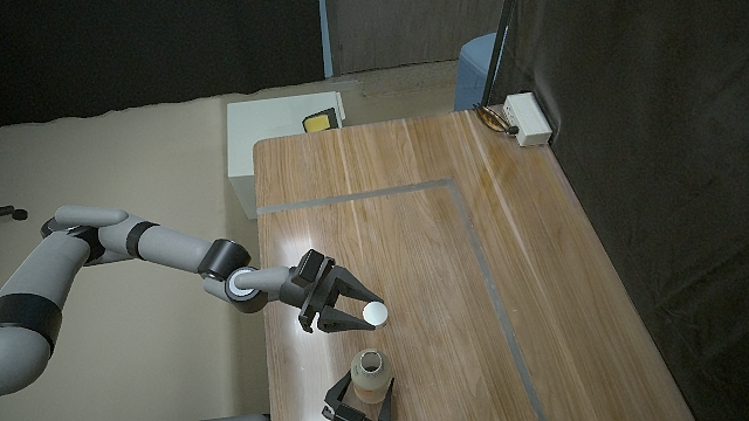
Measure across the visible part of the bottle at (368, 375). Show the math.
Actual size: about 6.4 cm
Edges: (351, 375), (392, 375)
Apparent size = 392 - 351 = 41 px
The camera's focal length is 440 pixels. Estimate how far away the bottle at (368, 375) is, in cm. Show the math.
Distance from the camera = focal length * actual size / apparent size = 440 * 6.4 / 41 = 68.7 cm
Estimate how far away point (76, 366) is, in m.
1.681
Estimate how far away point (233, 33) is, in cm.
209.5
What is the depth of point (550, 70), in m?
1.011
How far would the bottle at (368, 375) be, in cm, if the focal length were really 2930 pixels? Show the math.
Distance from the camera = focal length * actual size / apparent size = 2930 * 6.4 / 41 = 457.4 cm
